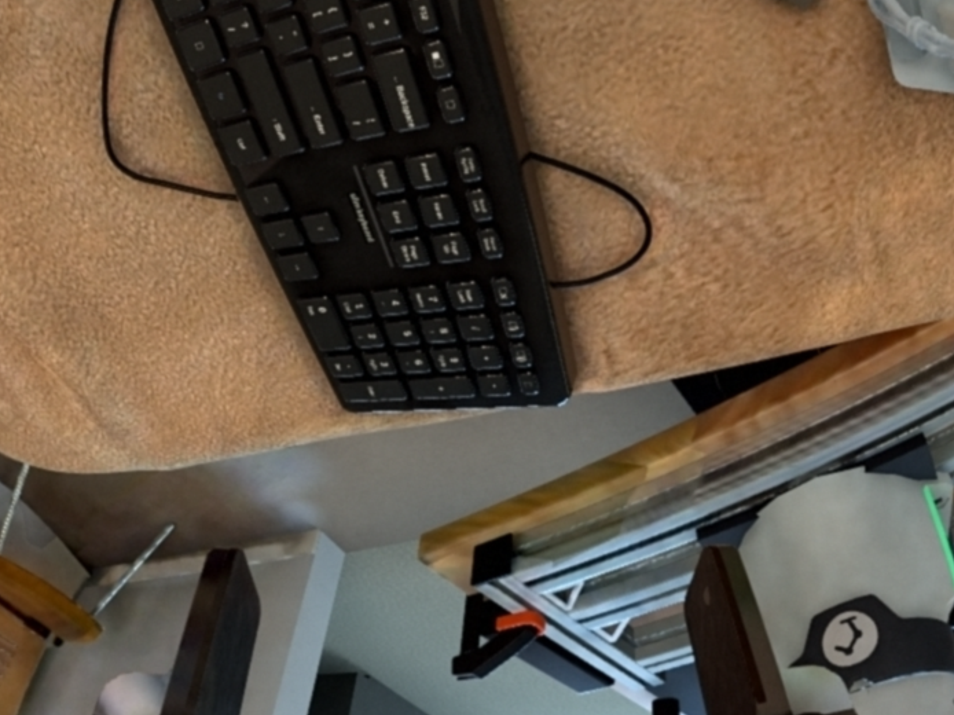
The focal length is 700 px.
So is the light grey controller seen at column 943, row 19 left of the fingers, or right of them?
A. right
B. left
A. right
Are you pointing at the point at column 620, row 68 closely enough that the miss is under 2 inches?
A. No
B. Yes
A. No
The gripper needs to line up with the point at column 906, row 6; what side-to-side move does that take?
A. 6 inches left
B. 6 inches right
B. 6 inches right
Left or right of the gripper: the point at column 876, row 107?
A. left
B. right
B. right
